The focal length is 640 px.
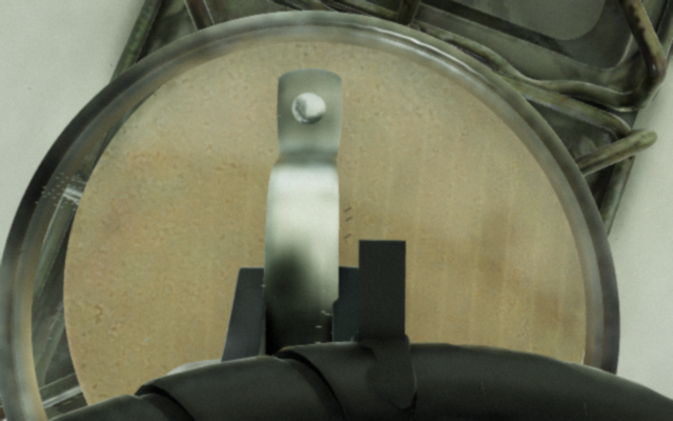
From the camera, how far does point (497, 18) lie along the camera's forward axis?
0.30m

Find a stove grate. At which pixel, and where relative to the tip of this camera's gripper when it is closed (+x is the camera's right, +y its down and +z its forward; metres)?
(589, 163), offset (0.100, -0.037, 0.088)

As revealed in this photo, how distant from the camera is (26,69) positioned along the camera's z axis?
0.27 metres

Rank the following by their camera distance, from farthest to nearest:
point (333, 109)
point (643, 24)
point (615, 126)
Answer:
point (615, 126) → point (643, 24) → point (333, 109)

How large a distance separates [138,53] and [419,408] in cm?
23.2

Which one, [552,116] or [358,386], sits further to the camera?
[552,116]

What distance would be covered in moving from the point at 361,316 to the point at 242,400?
0.02m

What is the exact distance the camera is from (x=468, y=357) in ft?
0.27

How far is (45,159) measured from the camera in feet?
0.56

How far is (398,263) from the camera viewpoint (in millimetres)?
79

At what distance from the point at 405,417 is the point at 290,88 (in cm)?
10.8

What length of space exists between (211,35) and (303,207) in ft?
0.23

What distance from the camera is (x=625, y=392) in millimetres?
87

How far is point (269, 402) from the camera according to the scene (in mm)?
71

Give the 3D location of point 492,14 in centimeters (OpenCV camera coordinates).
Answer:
(7.3, -9.2, 29.8)

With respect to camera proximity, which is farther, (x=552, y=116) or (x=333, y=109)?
(x=552, y=116)

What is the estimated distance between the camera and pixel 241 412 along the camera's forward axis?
0.07 metres

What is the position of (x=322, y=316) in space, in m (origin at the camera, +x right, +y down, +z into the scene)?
(-0.003, 0.021, 0.128)
